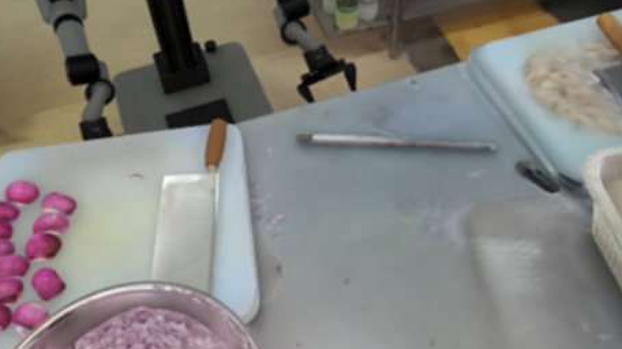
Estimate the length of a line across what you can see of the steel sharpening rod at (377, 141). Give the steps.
Actual size ≈ 32.5 cm
Endpoints: (297, 137), (496, 147)
Apparent size = √((496 − 297)² + (147 − 137)²) = 199 px
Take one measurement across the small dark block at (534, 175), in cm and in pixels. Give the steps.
Actual size ≈ 7.4 cm
Endpoints: (517, 162), (557, 192)
Apparent size = √((557 − 517)² + (192 − 162)²) = 50 px
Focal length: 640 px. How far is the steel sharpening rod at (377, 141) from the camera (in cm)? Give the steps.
Depth = focal length × actual size ÷ apparent size = 640 × 32.5 ÷ 199 = 104.5 cm
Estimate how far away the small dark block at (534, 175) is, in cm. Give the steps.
Depth = focal length × actual size ÷ apparent size = 640 × 7.4 ÷ 50 = 94.7 cm
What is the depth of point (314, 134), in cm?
106.6
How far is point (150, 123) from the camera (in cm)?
201.8
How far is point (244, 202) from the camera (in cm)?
95.7
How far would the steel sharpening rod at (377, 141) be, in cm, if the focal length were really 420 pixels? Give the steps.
Depth = focal length × actual size ÷ apparent size = 420 × 32.5 ÷ 199 = 68.6 cm
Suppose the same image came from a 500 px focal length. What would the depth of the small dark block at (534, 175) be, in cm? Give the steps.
Depth = focal length × actual size ÷ apparent size = 500 × 7.4 ÷ 50 = 74.0 cm
